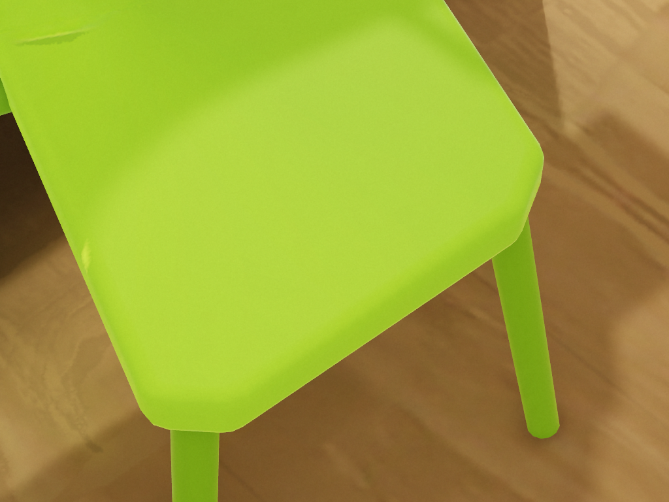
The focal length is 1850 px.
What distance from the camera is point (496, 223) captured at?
81.5 cm

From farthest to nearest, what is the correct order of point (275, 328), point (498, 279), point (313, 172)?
point (498, 279) → point (313, 172) → point (275, 328)

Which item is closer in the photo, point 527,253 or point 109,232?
point 109,232

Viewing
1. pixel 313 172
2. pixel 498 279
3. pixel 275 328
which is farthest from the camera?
pixel 498 279

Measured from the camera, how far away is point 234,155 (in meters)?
0.836

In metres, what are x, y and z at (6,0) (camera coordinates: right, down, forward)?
(-0.158, -0.121, 0.893)

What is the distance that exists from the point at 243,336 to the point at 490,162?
14.4 centimetres

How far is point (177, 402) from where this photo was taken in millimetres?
760

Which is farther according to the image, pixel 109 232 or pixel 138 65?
pixel 138 65

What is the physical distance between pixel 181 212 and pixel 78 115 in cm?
7.6

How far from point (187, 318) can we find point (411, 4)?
210 millimetres

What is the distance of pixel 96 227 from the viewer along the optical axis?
0.811 metres

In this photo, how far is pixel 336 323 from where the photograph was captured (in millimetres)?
782

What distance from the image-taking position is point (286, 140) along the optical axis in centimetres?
84.1

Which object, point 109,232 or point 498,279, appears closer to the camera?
point 109,232

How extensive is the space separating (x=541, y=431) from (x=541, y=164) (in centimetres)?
21.1

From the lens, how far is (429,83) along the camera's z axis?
86.2 centimetres

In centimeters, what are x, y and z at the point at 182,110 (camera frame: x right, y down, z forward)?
(-7.0, -6.5, 85.2)

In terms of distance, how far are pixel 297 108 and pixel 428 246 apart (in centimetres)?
9.8

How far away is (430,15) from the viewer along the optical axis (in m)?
0.889

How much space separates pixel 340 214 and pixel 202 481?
131 mm

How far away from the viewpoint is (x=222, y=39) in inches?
34.58

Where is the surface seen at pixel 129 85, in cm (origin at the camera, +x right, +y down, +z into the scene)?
(-9.6, -7.7, 86.0)
